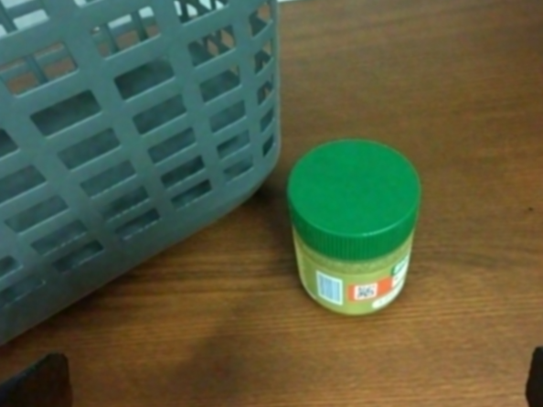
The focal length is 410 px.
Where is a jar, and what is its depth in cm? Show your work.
Pixel: (367, 294)
Endpoints: (298, 269), (405, 272)
Size in the image = √((405 - 298)² + (272 - 269)²) = 107 px
Real size ≈ 6.0 cm
Depth = focal length · real size / size in the image = 410 · 6.0 / 107 = 23.0 cm
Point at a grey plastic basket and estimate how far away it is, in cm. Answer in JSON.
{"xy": [141, 176], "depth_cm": 22.0}
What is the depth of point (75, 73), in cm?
16.5
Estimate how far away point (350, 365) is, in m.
0.227
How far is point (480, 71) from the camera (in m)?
0.389
